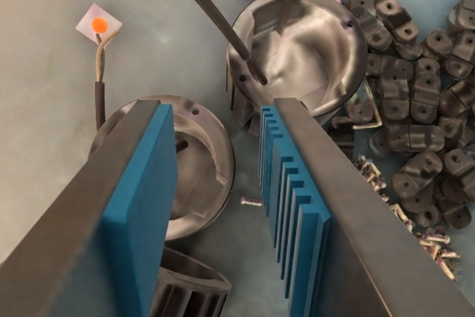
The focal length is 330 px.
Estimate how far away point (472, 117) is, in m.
0.15
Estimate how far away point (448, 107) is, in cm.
14.4
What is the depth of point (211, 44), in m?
0.16
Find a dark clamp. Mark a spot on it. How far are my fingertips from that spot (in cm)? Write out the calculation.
Where the fingertips would meet: pixel (217, 141), depth ≈ 8.6 cm
Dark clamp: pixel (414, 182), depth ≈ 13.9 cm
Forward = object depth − fingertip depth = 13.9 − 8.6 = 5.3 cm
Right of the fingertips ≈ 8.2 cm
Down from the fingertips ≈ 1.4 cm
Distance = √(forward² + right² + down²) = √(5.3² + 8.2² + 1.4²) = 9.9 cm
